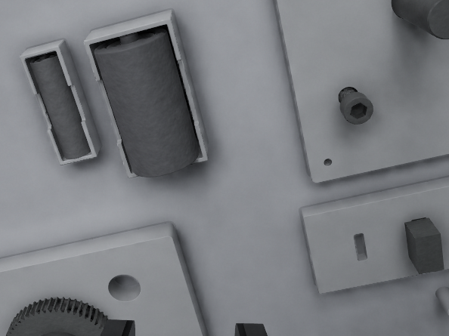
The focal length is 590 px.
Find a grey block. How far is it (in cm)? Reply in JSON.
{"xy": [425, 247], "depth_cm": 27.6}
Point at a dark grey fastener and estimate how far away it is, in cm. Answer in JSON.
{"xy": [351, 106], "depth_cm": 24.7}
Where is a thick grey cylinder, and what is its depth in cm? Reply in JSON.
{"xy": [133, 98], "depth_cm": 24.5}
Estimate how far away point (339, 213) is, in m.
0.29
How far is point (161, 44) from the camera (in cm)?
24.2
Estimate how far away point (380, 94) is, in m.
0.27
